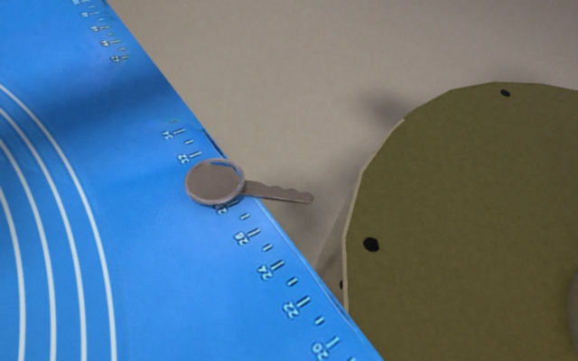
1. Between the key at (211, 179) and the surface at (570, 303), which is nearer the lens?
the key at (211, 179)
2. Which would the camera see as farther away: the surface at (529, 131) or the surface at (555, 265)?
the surface at (529, 131)
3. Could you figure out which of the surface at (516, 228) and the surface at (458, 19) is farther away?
the surface at (458, 19)
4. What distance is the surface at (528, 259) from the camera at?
11.1in
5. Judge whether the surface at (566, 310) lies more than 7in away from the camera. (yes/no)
yes
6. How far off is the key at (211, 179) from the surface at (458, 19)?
59.9in
